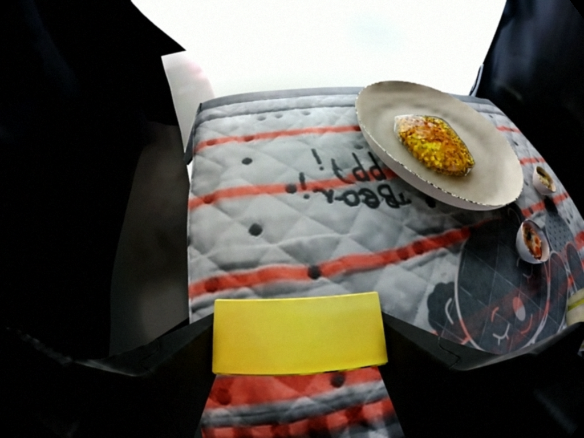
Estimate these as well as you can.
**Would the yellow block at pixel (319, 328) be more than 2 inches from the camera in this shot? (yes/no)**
yes

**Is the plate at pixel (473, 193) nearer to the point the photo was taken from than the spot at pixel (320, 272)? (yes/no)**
no

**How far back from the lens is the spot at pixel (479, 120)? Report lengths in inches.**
9.1

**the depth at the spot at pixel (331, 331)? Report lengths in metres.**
0.075

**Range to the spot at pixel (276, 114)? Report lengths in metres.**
0.245

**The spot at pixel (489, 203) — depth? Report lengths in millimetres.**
174

